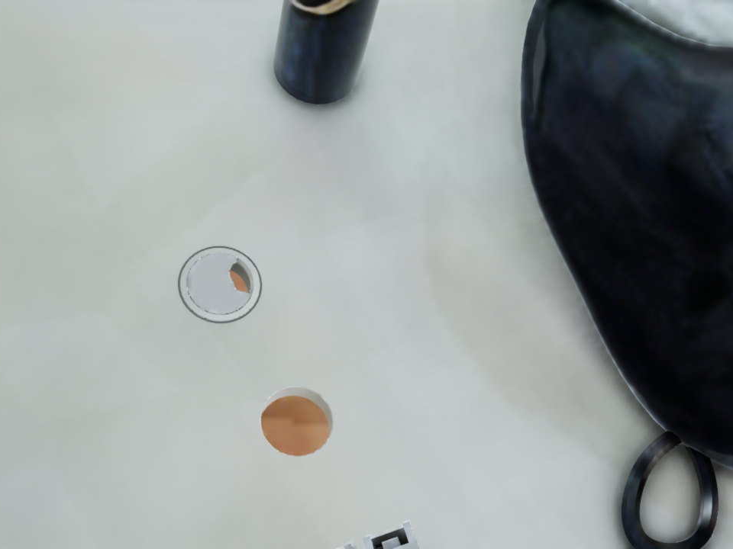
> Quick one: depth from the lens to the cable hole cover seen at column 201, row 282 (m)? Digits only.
1.167
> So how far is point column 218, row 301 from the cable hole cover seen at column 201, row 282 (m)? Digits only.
0.020
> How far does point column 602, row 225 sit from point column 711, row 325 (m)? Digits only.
0.110
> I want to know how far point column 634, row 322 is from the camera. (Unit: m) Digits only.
1.135
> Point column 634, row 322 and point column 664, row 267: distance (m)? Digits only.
0.050
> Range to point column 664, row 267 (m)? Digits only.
1.113
